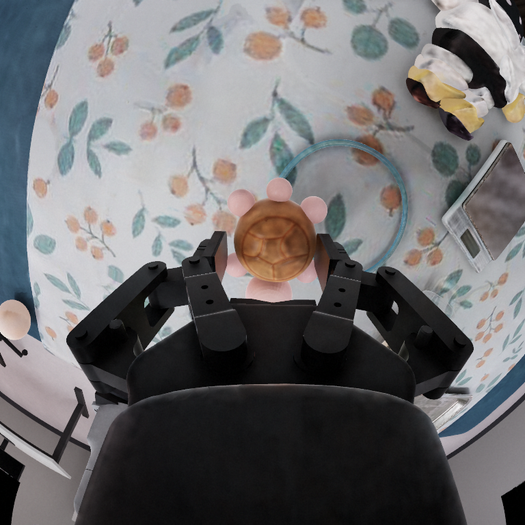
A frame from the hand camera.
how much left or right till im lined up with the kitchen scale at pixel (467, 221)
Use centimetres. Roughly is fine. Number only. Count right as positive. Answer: 20
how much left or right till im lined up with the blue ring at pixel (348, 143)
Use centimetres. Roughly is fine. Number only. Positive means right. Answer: 6
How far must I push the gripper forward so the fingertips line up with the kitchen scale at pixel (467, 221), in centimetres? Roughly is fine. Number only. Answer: 7
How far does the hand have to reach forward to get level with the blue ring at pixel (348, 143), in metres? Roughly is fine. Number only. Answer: 0.07
